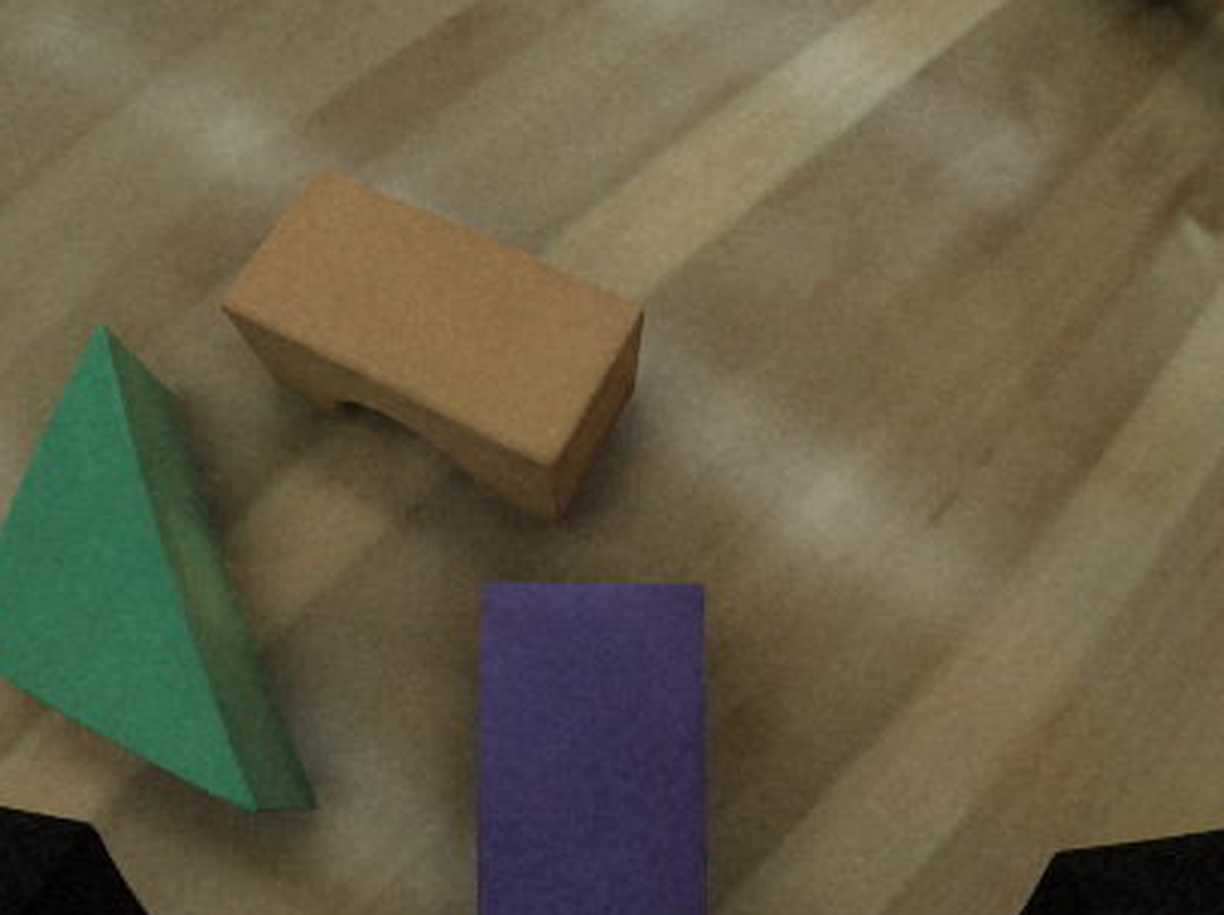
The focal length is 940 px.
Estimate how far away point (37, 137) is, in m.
0.224
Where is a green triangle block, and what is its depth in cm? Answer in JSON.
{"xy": [149, 659], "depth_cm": 14.9}
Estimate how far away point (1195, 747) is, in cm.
18.9
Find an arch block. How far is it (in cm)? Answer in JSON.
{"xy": [485, 363], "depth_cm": 16.7}
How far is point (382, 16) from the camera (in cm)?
23.9
